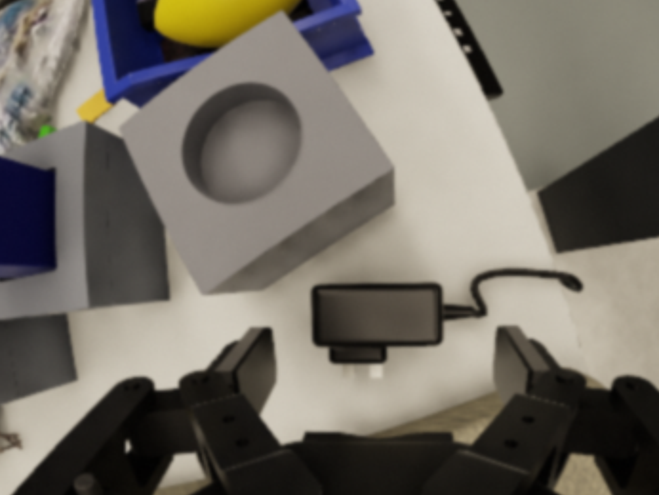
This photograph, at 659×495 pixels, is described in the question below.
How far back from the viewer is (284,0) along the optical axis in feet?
0.670

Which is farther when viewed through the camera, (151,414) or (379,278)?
(379,278)

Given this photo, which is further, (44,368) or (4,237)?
(44,368)

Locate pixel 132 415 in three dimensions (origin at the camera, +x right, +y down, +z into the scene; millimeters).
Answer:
(-48, 38, 90)

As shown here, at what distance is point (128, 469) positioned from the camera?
8.4 centimetres

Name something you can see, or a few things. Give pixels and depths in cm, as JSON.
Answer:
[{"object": "black power adapter", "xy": [423, 309], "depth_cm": 18.5}, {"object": "grey block", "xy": [237, 160], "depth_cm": 19.3}]

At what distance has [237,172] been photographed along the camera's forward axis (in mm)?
192

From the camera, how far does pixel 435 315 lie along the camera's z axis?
184 mm

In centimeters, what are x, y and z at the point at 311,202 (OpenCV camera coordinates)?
(-0.7, -1.7, 16.5)

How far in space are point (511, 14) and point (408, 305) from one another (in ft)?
3.569

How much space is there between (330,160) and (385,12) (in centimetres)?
15.1

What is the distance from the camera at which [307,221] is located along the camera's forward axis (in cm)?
16.5

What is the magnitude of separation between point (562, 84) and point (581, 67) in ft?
0.282

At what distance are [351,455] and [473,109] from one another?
0.219 metres

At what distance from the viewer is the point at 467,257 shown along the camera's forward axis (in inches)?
9.14

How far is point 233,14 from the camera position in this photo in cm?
19.6

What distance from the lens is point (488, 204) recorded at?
23.2cm

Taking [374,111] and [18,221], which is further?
[374,111]
